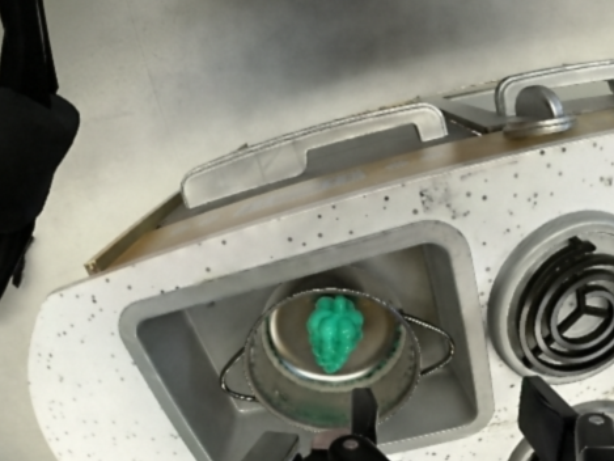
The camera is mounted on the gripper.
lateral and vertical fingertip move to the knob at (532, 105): Right by 9.3 cm, then up by 13.9 cm
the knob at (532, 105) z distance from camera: 28.6 cm
